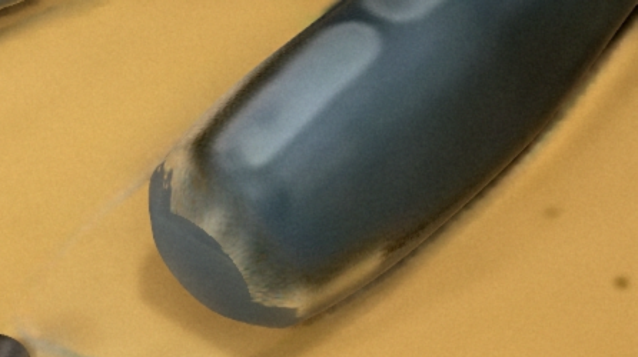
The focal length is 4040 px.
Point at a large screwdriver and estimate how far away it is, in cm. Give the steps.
Position in the image: (324, 203)
Edges: (310, 24), (462, 206)
Apparent size = √((462 − 310)² + (206 − 24)²) = 237 px
Actual size ≈ 3.3 cm
Distance from the camera = focal length × actual size / apparent size = 4040 × 3.3 / 237 = 56.3 cm
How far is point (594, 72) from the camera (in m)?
0.58
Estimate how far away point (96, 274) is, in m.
0.56
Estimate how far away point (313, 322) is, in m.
0.56
